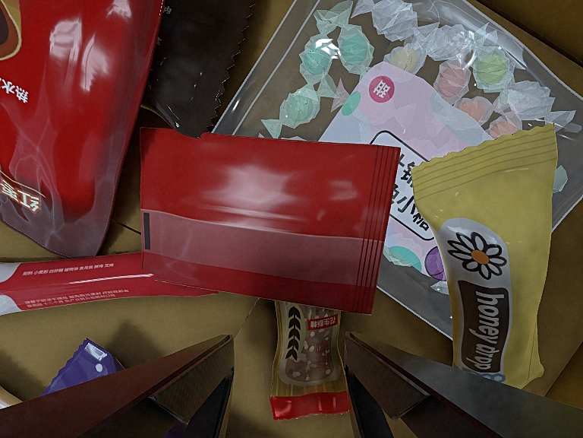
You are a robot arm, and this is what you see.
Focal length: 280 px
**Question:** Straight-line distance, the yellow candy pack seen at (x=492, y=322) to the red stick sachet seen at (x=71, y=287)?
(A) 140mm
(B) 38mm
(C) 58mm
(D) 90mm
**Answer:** A

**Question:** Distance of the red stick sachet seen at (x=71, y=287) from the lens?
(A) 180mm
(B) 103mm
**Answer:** B

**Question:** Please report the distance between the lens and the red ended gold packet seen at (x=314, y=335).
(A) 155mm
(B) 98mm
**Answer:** B

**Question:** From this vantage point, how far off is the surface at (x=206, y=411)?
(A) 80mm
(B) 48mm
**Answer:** A

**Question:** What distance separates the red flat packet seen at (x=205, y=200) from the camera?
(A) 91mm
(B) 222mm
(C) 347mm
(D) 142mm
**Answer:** A

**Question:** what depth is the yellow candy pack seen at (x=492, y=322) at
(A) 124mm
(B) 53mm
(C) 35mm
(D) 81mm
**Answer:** D

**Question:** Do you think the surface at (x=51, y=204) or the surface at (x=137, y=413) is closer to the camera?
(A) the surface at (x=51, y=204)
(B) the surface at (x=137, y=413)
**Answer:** B

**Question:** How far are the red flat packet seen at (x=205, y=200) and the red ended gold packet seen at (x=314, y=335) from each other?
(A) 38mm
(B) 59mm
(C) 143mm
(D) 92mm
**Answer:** B

